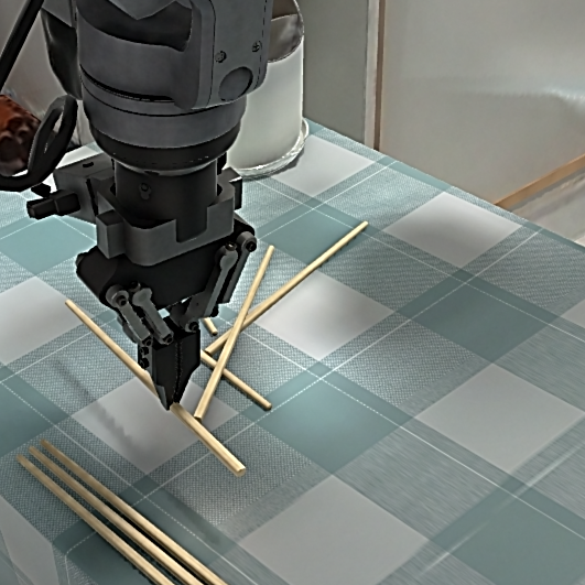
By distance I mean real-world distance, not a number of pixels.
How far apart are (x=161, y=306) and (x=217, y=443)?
0.287 feet

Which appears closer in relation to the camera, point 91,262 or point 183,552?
point 91,262

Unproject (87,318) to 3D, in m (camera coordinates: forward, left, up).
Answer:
(0.707, 0.130, -0.017)

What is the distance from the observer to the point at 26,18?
46.4cm

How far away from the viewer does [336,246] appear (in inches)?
33.75

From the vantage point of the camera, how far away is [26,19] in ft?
1.526

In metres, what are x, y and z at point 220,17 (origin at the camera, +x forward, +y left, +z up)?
(0.435, 0.028, 0.105)

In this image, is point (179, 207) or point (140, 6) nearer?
point (140, 6)

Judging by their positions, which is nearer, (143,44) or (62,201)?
(143,44)

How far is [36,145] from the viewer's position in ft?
1.836

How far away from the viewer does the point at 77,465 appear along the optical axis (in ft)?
2.181

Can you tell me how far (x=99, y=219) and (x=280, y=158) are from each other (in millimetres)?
448

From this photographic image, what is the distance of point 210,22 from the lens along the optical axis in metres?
0.435

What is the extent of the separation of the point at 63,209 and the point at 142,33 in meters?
0.138

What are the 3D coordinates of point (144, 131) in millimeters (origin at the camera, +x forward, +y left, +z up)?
(482, 63, 69)

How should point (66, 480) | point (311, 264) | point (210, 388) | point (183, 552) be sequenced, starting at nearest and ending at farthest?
point (183, 552) < point (66, 480) < point (210, 388) < point (311, 264)

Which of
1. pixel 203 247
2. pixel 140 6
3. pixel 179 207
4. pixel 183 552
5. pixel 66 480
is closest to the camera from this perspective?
pixel 140 6

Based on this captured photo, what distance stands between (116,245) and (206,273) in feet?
0.207

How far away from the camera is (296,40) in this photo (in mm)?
952

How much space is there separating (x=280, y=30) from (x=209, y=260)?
0.417 m

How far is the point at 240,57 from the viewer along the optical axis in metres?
0.452

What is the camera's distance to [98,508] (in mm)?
637

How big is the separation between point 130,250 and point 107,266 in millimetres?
17
